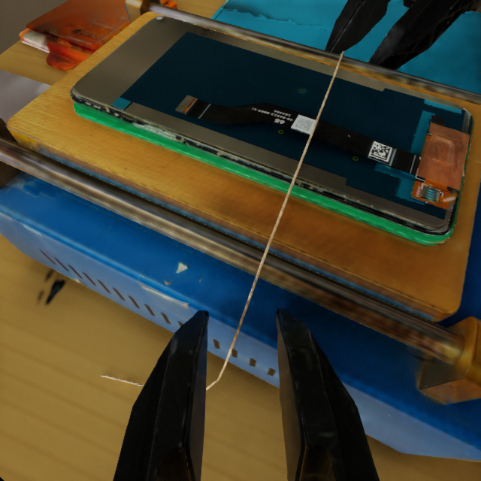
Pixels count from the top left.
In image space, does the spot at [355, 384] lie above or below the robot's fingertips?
below
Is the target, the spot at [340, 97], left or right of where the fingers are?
right
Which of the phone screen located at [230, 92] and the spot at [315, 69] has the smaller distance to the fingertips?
the phone screen located at [230, 92]
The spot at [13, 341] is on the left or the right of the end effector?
left
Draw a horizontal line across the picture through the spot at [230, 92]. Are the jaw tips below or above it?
below
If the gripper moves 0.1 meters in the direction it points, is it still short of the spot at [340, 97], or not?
nope
